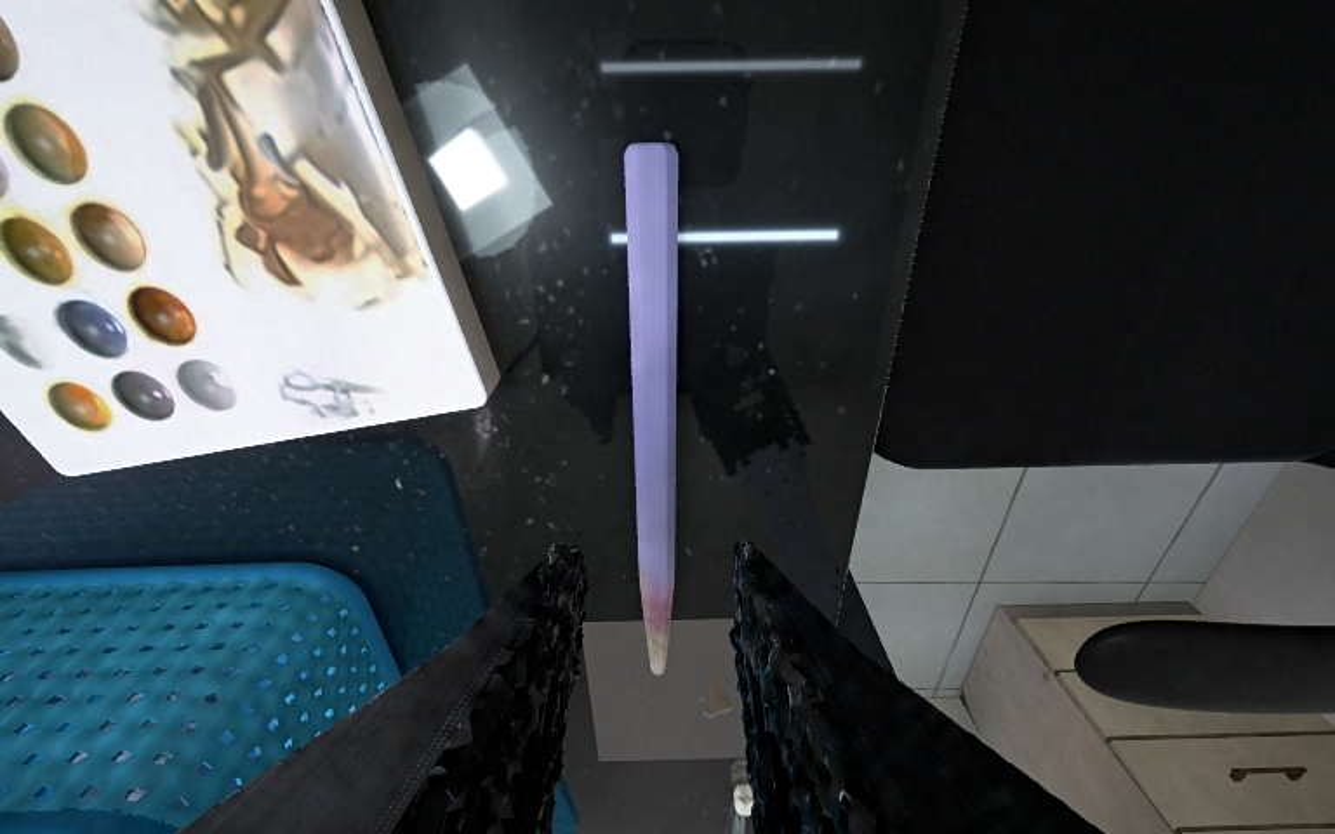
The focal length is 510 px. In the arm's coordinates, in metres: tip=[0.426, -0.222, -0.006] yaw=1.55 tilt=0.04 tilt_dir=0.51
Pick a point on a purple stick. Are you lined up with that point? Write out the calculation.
Purple stick: pixel (661, 211)
Where the gripper would land: (657, 487)
Offset right in the image: about 0.001 m
Offset up in the image: about 0.060 m
Image right, in the arm's axes = (cos(yaw), sin(yaw)) = (cos(1.55), sin(1.55)) = (0.021, 1.000)
Image up, in the arm's axes = (-sin(yaw), cos(yaw)) = (-1.000, 0.021)
Move = offset right * image right + offset up * image up = 0.001 * (0.021, 1.000) + 0.060 * (-1.000, 0.021) = (-0.060, 0.002) m
New position = tip + move = (0.426, -0.222) + (-0.060, 0.002) = (0.366, -0.220) m
Distance to move = sqrt((-0.060)^2 + 0.002^2) = 0.060 m
Lined up (within 0.02 m)? 0.060 >= 0.02, so no
